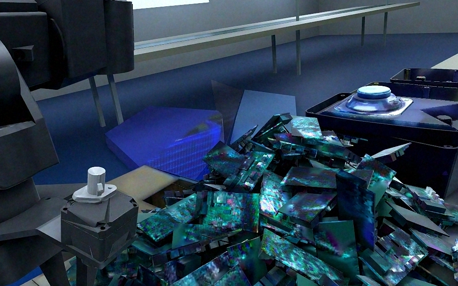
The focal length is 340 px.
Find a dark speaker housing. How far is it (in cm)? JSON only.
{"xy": [349, 110], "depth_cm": 54.4}
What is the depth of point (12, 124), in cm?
20.4
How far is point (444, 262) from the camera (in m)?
0.339
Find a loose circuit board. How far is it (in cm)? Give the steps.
Pixel: (219, 203)
Edges: (226, 228), (228, 192)
Span in pixels = sqrt((228 - 226)^2 + (228 - 192)^2) = 36 px
Physical span ≈ 3.4 cm
Depth = focal length * physical span / span in pixels = 340 * 3.4 / 36 = 32.1 cm
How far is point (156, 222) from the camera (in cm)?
33.5
